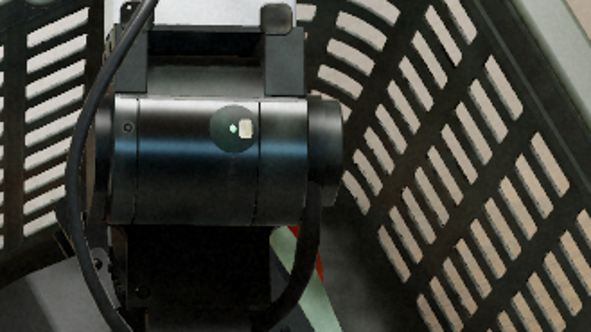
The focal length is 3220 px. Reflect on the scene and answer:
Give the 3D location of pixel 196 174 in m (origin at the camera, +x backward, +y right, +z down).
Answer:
(-1.087, -0.033, 0.003)

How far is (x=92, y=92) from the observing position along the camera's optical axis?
40.07 inches

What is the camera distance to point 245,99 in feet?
3.578

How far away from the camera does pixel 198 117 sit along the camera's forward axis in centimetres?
108.6

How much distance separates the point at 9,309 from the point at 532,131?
21.5cm

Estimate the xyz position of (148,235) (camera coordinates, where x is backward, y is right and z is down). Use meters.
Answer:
(-1.134, -0.052, 0.025)

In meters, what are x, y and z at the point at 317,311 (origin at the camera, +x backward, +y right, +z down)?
(-1.354, 0.009, 0.061)

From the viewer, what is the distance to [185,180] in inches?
42.80

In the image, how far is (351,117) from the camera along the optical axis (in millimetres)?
1364

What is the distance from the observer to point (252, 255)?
3.727 ft

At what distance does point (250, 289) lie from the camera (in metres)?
1.132

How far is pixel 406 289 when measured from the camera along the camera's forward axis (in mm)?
1396

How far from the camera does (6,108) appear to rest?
1.257 m
